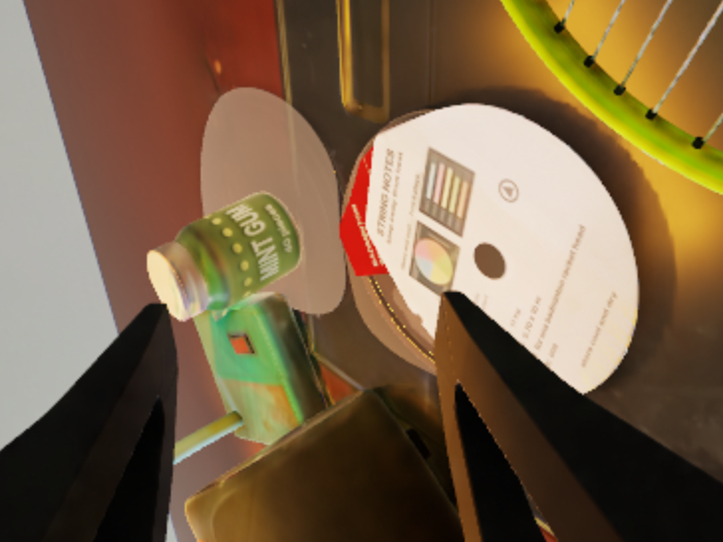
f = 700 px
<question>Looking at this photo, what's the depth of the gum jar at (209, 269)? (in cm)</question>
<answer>34.1</answer>
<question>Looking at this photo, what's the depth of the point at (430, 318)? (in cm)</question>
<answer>30.6</answer>
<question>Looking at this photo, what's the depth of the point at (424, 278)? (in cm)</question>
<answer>29.7</answer>
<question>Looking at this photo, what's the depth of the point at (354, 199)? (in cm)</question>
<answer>31.4</answer>
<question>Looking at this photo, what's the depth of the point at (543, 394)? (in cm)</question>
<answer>8.0</answer>
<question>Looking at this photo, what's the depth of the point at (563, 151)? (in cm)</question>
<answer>22.1</answer>
